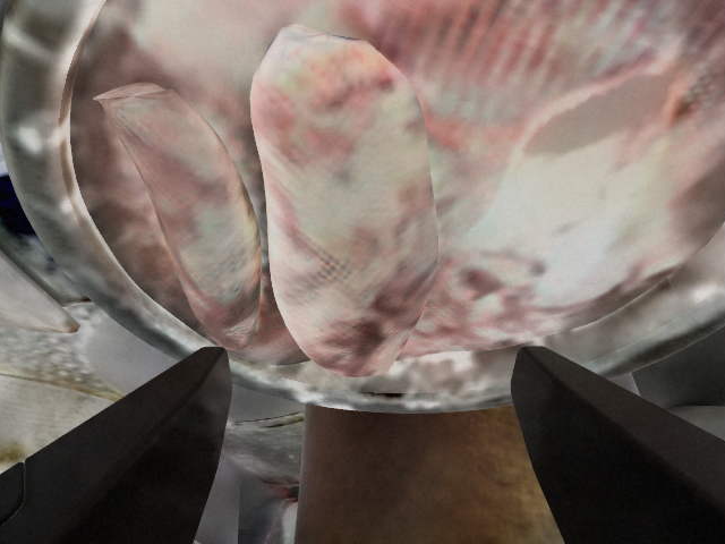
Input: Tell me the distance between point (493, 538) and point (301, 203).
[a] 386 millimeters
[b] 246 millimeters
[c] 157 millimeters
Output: c
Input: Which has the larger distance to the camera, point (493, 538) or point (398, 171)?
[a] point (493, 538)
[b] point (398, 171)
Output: a
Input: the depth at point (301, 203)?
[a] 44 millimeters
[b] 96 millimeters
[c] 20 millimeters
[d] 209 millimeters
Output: b
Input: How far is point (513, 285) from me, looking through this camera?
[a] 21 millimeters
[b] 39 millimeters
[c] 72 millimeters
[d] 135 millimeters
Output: d
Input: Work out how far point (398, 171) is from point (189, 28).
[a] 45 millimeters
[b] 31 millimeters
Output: a
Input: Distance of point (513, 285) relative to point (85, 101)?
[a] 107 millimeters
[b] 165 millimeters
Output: a
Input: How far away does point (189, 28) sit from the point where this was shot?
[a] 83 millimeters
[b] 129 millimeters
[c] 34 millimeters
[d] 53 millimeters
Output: a
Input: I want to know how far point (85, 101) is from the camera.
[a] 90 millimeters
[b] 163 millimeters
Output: a
